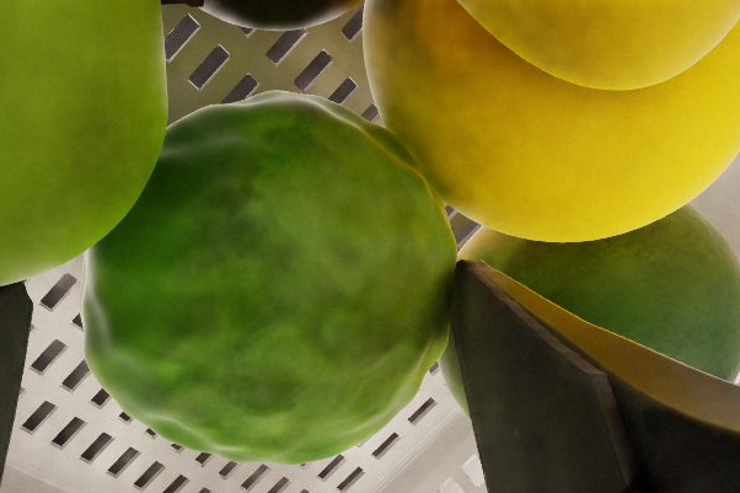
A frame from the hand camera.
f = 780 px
Query: What direction, left or right, puts the gripper in line with pixel <674, 85>? Reply in plain English.
Result: Pixel <674, 85> is positioned to the gripper's right.
Query: Along the approach axis, how far is pixel <425, 389> ahead of the jaws? Reply in plain English.
Result: Only counting the approach direction, pixel <425, 389> is forward of the fingertip plane by 1.9 centimetres.
Query: How far must the jaws travel forward to reach the level of pixel <674, 85>? Reply in plain English.
Result: Moving straight along its axis, the tool tip reaches the level of pixel <674, 85> after 0.6 centimetres.
Query: how far in front of the tool tip is pixel <566, 273>, along the approach
Reply in plain English.
Result: The gripper's remaining advance to be level with pixel <566, 273> is 0.9 centimetres.
